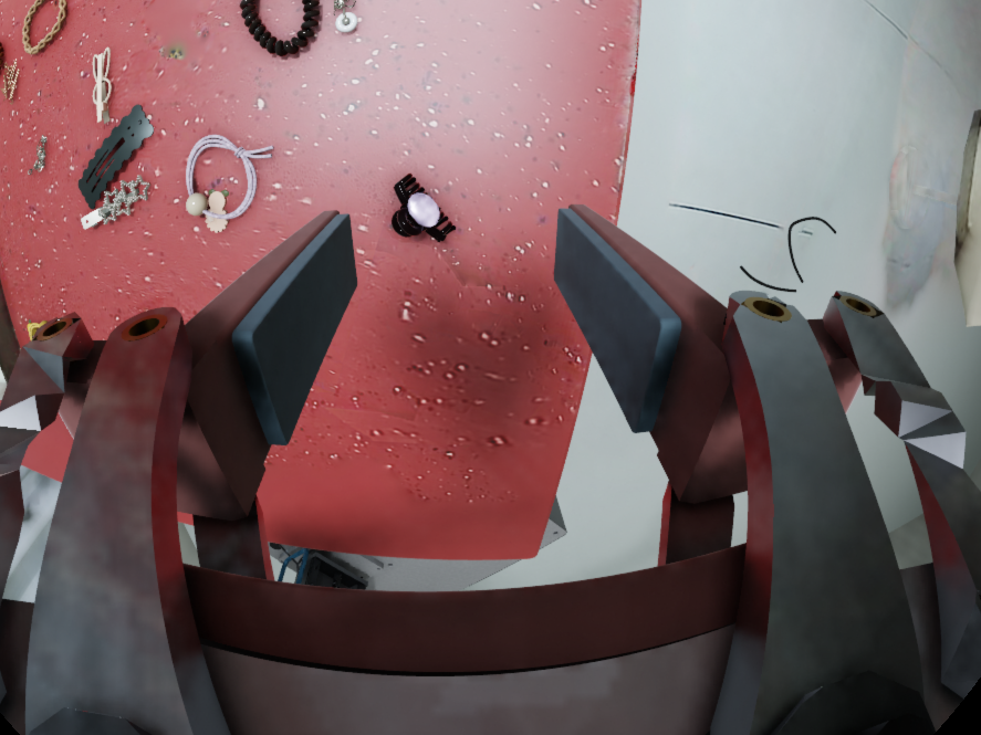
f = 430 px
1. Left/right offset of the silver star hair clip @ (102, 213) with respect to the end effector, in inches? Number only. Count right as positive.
-9.8
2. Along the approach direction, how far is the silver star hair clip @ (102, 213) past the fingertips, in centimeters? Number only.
13.1
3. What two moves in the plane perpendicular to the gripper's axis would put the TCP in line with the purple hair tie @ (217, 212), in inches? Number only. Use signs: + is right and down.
[-5.9, 0.6]
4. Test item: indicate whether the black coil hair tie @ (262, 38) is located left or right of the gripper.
left
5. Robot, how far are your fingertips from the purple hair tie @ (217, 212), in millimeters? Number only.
202
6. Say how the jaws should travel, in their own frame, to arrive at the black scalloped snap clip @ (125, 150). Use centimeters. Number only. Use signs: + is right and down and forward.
[-22.0, -3.6, 13.7]
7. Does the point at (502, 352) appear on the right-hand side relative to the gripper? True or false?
True
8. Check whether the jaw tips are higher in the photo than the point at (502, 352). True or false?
True
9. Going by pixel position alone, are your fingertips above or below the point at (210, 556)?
Above
